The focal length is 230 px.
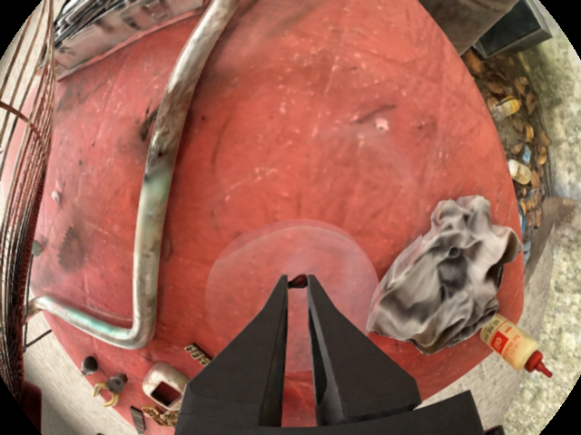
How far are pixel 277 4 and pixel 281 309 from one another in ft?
0.78

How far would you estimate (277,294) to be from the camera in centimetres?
8.8

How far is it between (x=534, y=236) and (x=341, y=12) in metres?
1.60

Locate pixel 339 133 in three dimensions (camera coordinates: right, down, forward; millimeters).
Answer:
(37, -63, 161)

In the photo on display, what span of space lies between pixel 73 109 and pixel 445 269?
1.366 feet

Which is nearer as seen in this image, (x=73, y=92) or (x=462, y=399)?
(x=462, y=399)

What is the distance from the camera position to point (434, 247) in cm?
16.1

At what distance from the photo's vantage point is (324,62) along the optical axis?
0.15 meters

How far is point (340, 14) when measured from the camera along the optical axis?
145mm

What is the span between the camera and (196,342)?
18.6cm

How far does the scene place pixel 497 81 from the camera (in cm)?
68.4

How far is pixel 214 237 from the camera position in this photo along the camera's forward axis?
17.2 cm

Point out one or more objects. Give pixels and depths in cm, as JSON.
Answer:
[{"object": "small compartmented casing", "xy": [155, 410], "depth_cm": 20.2}, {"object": "crumpled grey rag", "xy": [445, 291], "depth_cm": 15.7}]

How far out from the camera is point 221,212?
170mm

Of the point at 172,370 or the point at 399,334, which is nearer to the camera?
the point at 399,334

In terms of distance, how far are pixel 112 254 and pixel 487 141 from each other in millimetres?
391

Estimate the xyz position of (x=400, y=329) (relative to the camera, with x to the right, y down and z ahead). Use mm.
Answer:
(83, 85, 144)
